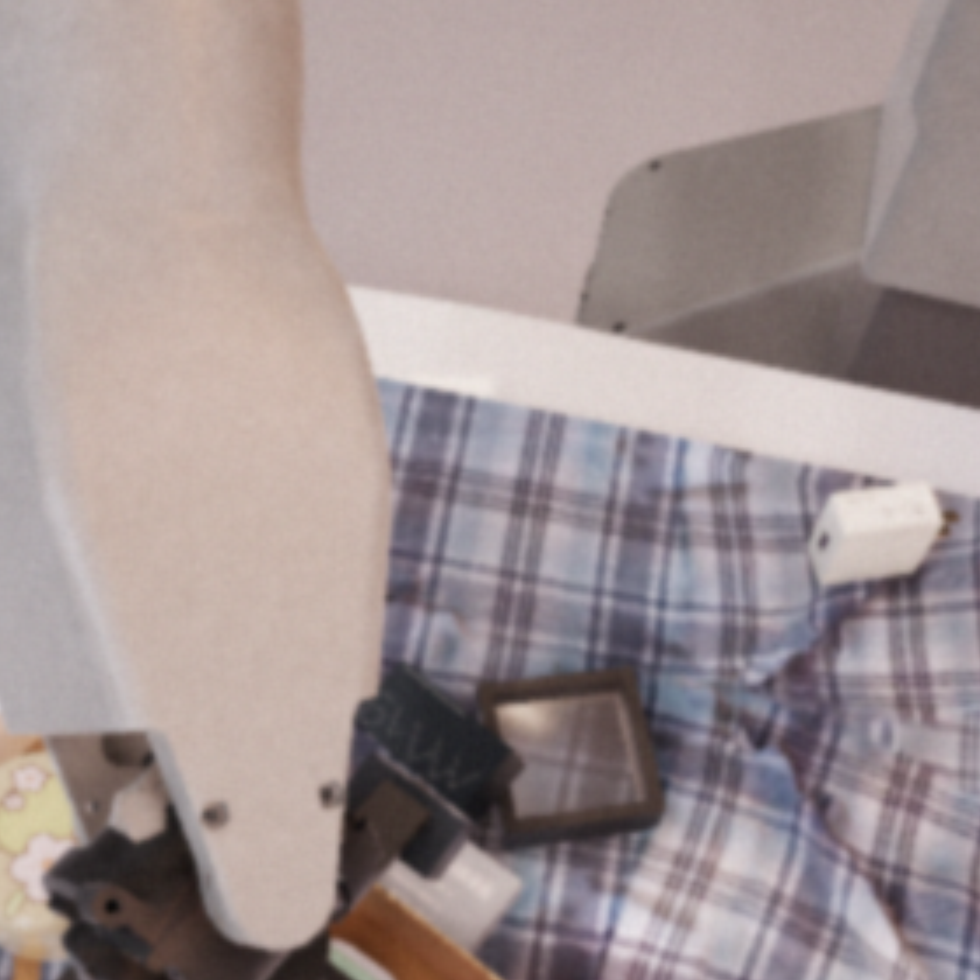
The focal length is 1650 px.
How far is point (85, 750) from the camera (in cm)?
44.6
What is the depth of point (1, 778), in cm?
63.0
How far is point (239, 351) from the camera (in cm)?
38.9
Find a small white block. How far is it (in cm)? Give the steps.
Pixel: (866, 530)
Edges: (809, 542), (958, 520)
Apparent size = √((958 - 809)² + (542 - 520)²) = 151 px
Physical size ≈ 7.0 cm
Depth = focal length · physical size / apparent size = 1650 · 7.0 / 151 = 76.5 cm
